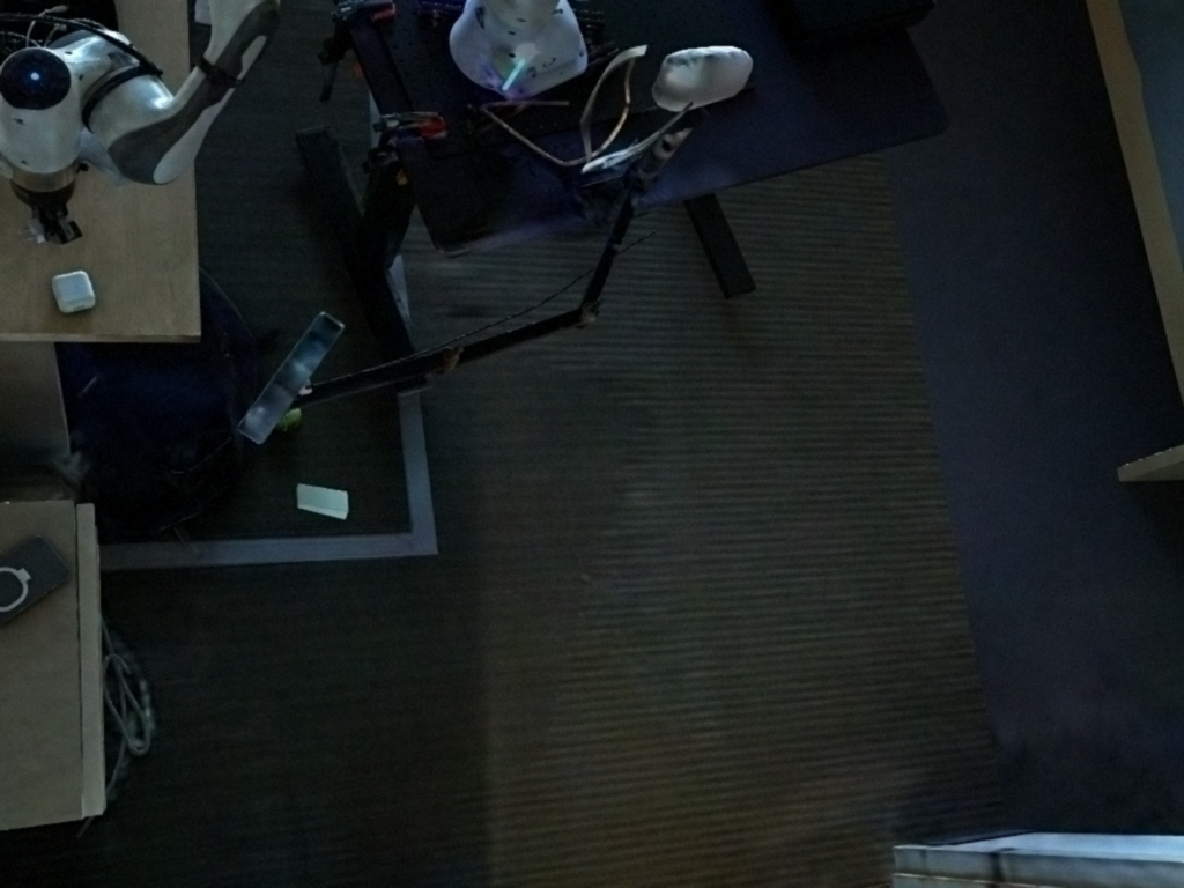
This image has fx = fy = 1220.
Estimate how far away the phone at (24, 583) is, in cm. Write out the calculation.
Physical span: about 6.8 cm
Opposite edges: (5, 556), (36, 600)
Span in pixels = sqrt((36 - 5)^2 + (600 - 556)^2) = 54 px
Distance from the camera = focal length * physical span / span in pixels = 1220 * 6.8 / 54 = 153.6 cm
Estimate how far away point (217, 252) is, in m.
2.49
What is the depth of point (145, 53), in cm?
176.2
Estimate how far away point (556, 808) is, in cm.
241.8
